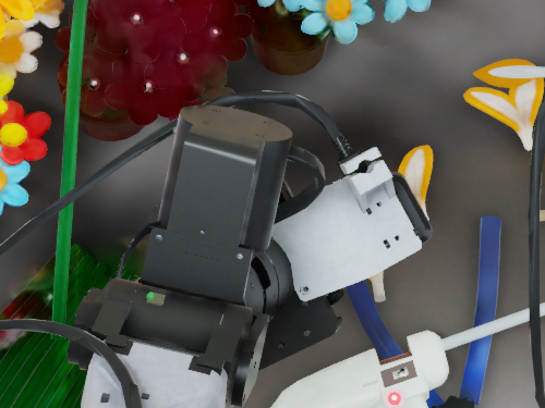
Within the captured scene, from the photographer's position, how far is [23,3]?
1633 millimetres

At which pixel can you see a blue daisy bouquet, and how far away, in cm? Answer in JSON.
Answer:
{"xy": [288, 39], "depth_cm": 173.8}

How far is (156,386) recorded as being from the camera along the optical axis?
1322 mm

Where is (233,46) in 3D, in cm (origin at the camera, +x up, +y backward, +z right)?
(9.1, -168.5, -2.2)

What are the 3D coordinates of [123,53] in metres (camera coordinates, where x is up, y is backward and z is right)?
(0.086, -1.688, -0.085)

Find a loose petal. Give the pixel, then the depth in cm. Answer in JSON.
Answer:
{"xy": [512, 68], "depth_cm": 176.4}

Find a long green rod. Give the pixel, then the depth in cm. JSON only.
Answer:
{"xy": [71, 150], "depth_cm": 168.0}

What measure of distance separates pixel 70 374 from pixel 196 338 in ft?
1.087

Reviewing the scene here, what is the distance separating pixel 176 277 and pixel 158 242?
0.064 ft

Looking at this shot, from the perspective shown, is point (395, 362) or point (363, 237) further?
point (395, 362)

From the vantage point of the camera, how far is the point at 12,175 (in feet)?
5.388

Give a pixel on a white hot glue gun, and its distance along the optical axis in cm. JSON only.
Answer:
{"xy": [423, 368], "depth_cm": 167.5}

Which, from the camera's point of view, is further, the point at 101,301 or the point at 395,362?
the point at 395,362

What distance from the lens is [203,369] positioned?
1.338 metres

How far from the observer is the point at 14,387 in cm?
167.9

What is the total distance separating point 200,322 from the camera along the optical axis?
1368 millimetres

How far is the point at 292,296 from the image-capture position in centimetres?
153.5

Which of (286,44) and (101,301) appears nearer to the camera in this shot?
(101,301)

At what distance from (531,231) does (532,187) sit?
0.023 meters

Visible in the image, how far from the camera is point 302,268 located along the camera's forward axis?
1.521 m

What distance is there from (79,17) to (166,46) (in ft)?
0.176
